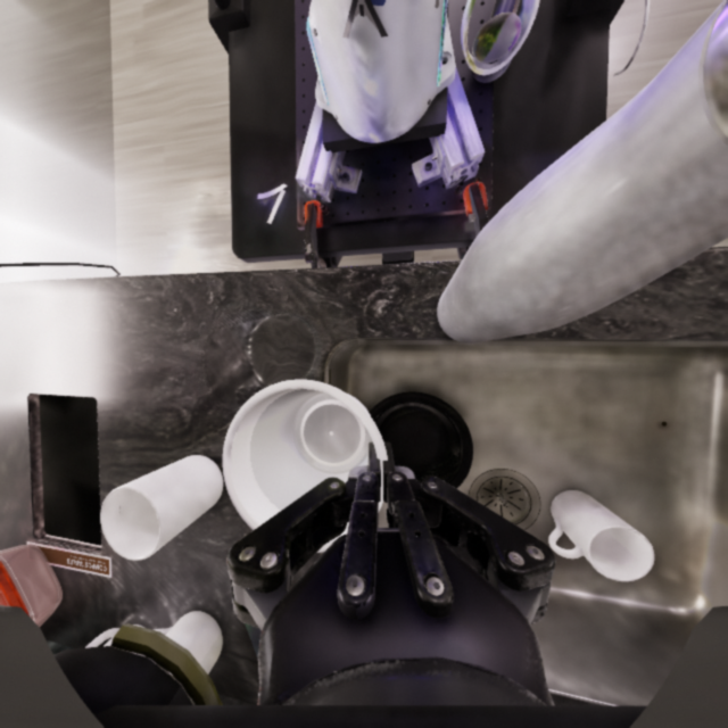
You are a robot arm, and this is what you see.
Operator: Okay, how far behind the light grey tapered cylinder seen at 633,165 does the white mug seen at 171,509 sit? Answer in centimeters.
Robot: 20 cm.
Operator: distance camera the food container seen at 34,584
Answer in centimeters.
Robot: 36 cm.
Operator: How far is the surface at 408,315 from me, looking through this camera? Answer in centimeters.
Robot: 28 cm.
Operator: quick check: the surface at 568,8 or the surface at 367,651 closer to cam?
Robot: The surface at 367,651.
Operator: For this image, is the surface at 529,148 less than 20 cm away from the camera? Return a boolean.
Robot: False
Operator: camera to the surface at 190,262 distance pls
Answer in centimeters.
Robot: 132 cm.
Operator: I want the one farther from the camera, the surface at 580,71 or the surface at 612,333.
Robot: The surface at 580,71.
